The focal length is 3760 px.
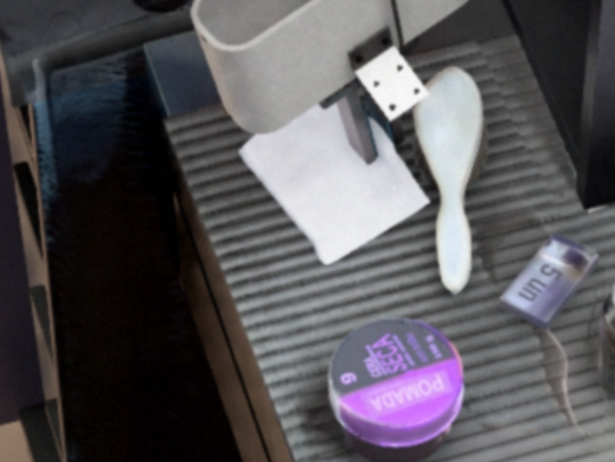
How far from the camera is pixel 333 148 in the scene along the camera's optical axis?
7.207 ft

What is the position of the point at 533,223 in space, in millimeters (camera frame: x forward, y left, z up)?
(2173, -131, 4)

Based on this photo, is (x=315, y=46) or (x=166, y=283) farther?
(x=166, y=283)

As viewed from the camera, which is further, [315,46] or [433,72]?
[433,72]

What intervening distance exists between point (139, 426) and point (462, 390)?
58.5cm

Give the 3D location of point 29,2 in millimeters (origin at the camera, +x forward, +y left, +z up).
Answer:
(2301, 170, 139)

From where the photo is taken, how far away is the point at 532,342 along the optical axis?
6.963 ft

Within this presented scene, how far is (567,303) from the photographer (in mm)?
2138

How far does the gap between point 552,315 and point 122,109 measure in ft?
1.140

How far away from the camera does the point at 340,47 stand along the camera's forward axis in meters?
2.059

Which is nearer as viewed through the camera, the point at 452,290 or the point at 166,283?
the point at 452,290

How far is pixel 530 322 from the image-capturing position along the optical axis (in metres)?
2.128

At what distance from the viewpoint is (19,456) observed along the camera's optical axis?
3204mm

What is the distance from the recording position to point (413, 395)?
204.1cm

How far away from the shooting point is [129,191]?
2.393m

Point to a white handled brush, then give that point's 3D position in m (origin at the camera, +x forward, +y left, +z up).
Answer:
(445, 119), at (2.182, -0.080, 0.064)

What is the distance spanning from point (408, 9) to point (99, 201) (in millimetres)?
385

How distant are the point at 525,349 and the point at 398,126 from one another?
15.5 centimetres
